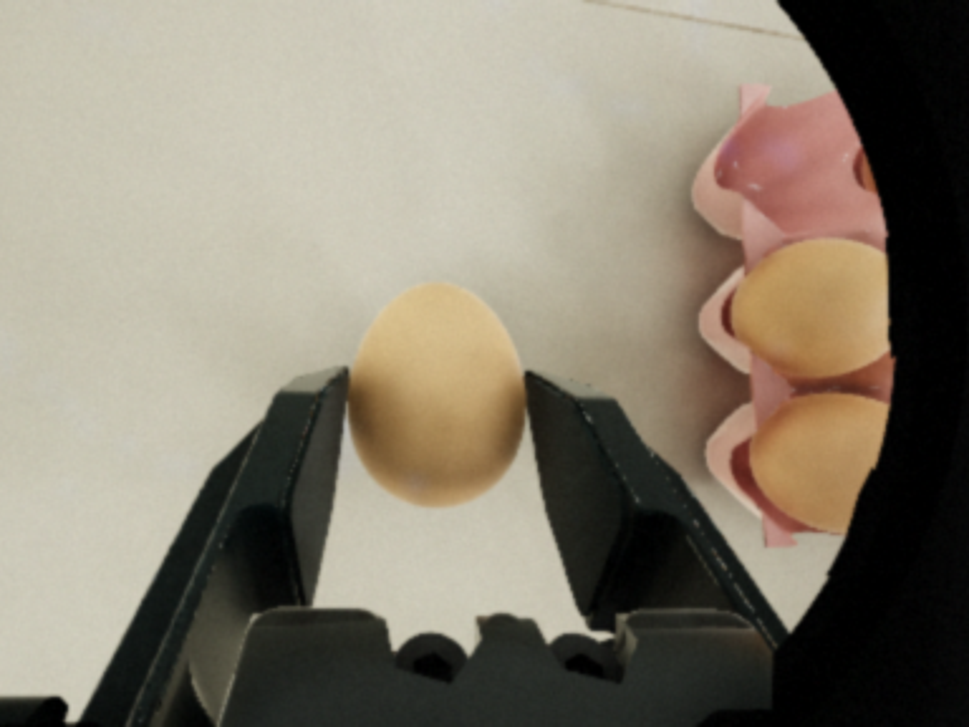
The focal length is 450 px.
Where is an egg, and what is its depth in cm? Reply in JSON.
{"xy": [458, 377], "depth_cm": 9.2}
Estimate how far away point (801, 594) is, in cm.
17.7
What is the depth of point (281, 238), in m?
0.15
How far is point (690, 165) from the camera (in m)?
0.18
